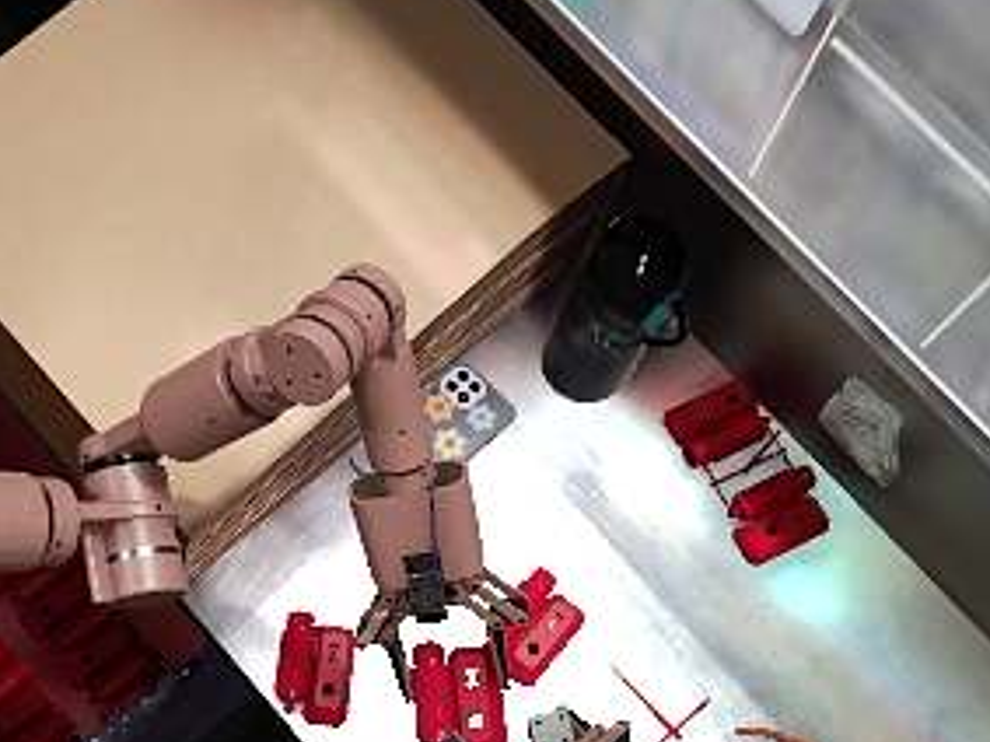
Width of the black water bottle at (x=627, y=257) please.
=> 0.11 m
